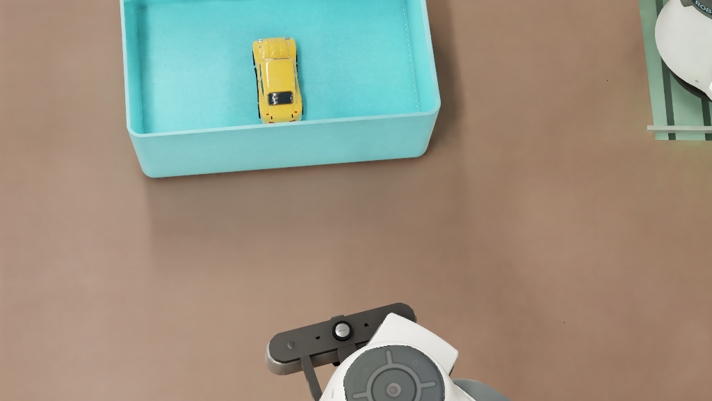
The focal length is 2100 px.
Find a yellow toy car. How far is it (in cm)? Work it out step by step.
Location: (282, 105)
Edges: (256, 82), (298, 78)
Apparent size = √((298 − 256)² + (82 − 78)²) = 42 px
Physical size ≈ 4.5 cm
Distance = focal length × physical size / apparent size = 2100 × 4.5 / 42 = 225.0 cm
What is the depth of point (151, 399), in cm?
208.5
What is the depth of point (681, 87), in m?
2.290
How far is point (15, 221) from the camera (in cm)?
218.7
